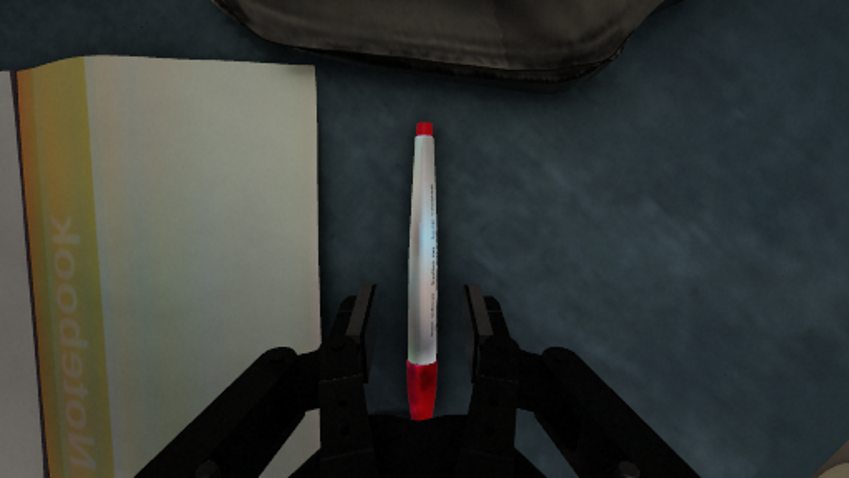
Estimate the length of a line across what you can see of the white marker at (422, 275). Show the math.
Real size ≈ 11.3 cm
Endpoints: (422, 122), (422, 364)
Size in the image = 364 - 122 = 242 px
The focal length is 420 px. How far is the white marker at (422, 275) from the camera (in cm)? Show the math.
Distance = focal length × real size / size in the image = 420 × 11.3 / 242 = 19.6 cm
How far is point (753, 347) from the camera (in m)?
0.213
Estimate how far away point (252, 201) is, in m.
0.202
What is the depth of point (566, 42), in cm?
17.2
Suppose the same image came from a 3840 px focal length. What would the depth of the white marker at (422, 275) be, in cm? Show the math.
Distance = focal length × real size / size in the image = 3840 × 11.3 / 242 = 179.3 cm
